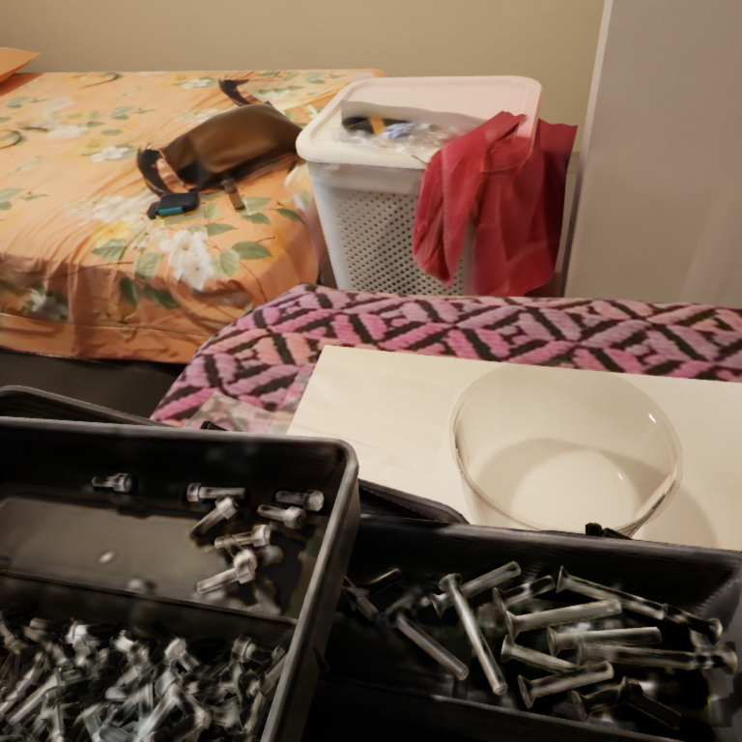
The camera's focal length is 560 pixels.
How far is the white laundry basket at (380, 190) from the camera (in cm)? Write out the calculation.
Physical size ≈ 36.5 cm
Opposite edges: (312, 185), (511, 185)
Apparent size = 511 - 312 = 199 px
Distance from the camera = focal length · physical size / apparent size = 560 · 36.5 / 199 = 102.7 cm
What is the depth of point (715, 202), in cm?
96.8
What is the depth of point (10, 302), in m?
1.44
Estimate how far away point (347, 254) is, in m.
1.15
